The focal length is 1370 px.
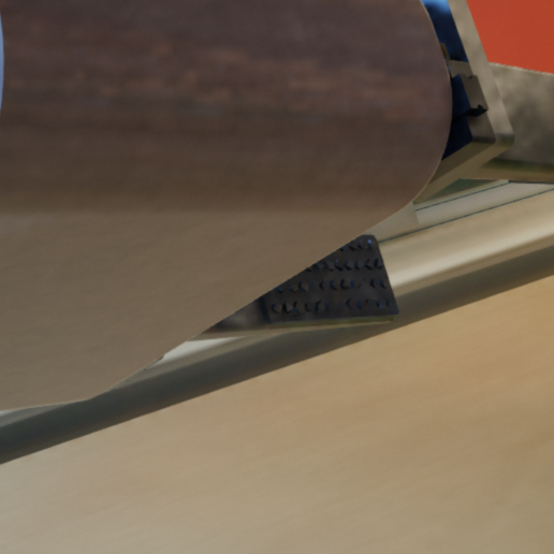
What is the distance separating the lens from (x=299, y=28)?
22.1cm

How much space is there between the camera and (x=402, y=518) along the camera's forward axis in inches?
26.59

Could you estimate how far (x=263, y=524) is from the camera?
69.2 centimetres

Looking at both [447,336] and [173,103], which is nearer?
[173,103]

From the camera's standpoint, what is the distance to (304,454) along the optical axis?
2.510 ft

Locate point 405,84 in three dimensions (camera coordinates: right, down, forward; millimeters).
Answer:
(22, -33, 236)

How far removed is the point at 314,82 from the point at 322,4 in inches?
0.63

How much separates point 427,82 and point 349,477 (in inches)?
20.03

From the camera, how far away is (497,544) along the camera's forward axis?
63.6 cm

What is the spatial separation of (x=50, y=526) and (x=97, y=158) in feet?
1.841

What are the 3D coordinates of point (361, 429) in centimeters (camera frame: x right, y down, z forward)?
(4.8, 8.8, 78.5)

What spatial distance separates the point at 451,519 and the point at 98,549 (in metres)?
0.178

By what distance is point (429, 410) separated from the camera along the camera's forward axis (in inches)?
31.36

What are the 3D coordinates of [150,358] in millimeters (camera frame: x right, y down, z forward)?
(-28, 18, 306)

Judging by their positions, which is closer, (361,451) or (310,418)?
(361,451)

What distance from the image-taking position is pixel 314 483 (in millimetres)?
728

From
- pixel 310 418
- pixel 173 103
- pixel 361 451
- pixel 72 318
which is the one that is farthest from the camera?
pixel 310 418

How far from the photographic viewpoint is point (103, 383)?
31.6cm

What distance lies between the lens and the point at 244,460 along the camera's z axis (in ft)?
2.529

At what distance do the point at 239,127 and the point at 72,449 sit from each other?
637 millimetres

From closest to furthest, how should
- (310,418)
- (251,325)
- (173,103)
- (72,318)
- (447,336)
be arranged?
(173,103) < (72,318) < (251,325) < (310,418) < (447,336)

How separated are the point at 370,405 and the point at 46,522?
0.204 m

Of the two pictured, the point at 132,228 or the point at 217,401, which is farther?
the point at 217,401
